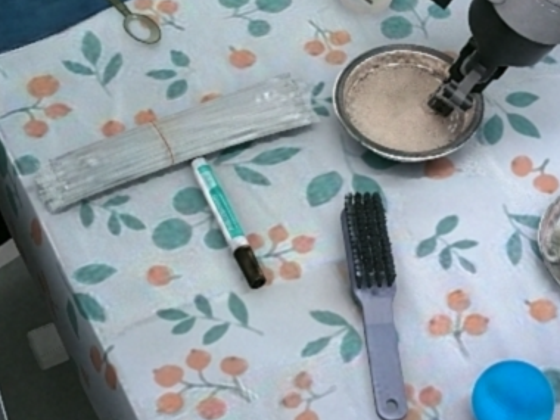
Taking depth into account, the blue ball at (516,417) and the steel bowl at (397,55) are 0.383 m apart.
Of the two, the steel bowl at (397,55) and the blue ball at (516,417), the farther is the steel bowl.
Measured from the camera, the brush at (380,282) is 1.096 m away.
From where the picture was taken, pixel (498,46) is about 1.058 m away.
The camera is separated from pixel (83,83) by 1.237 m.
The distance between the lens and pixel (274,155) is 1.197 m.
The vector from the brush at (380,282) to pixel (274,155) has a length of 0.172 m.
